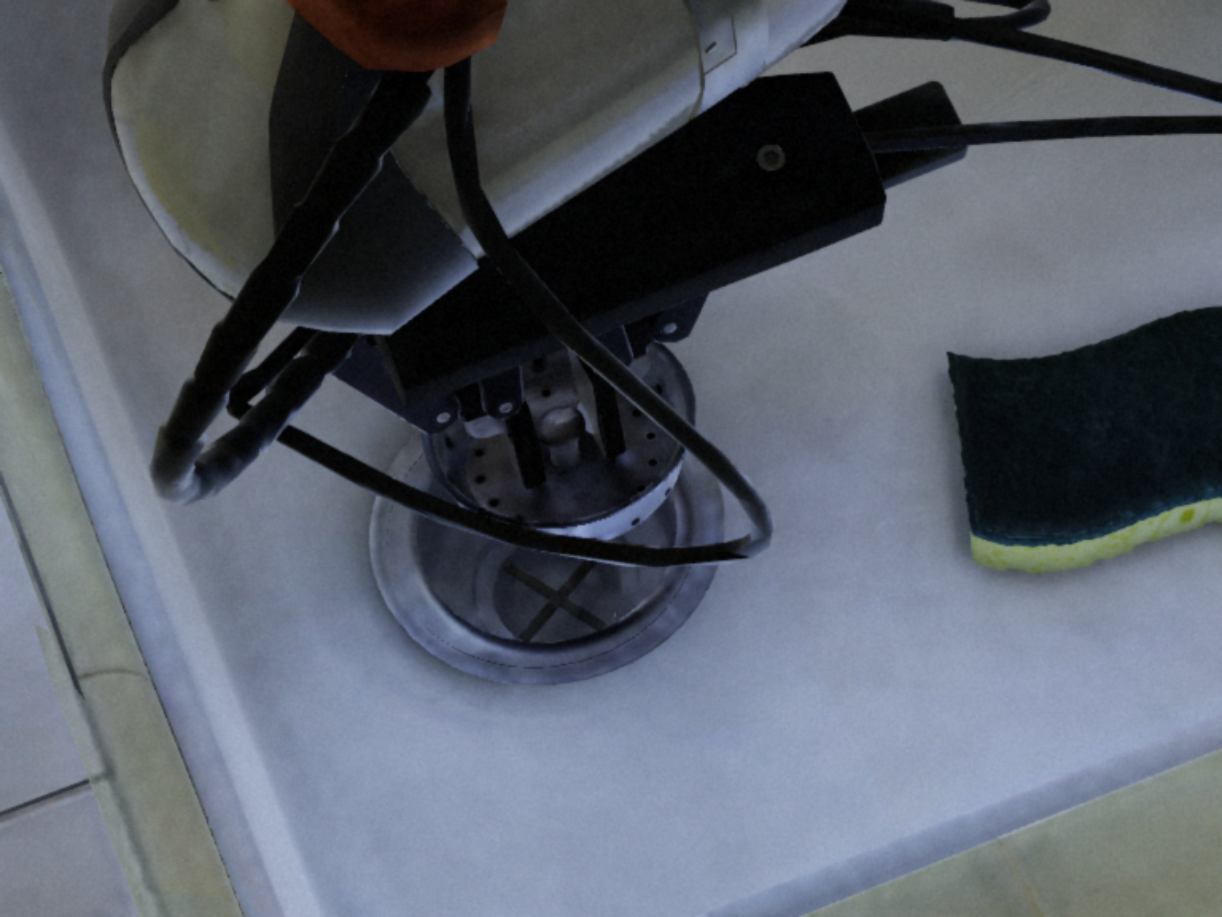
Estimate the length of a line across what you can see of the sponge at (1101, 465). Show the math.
Physical span ≈ 7.0 cm
Opposite edges: (1083, 345), (1115, 555)
Apparent span = √((1115 − 1083)² + (555 − 345)²) = 212 px
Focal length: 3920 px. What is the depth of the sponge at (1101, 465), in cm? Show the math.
Depth = focal length × physical span ÷ apparent span = 3920 × 7.0 ÷ 212 = 129.4 cm
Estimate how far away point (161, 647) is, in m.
1.056
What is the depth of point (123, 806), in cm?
100.4
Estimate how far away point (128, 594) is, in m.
1.064
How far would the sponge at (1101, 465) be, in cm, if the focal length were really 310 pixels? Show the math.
Depth = focal length × physical span ÷ apparent span = 310 × 7.0 ÷ 212 = 10.2 cm
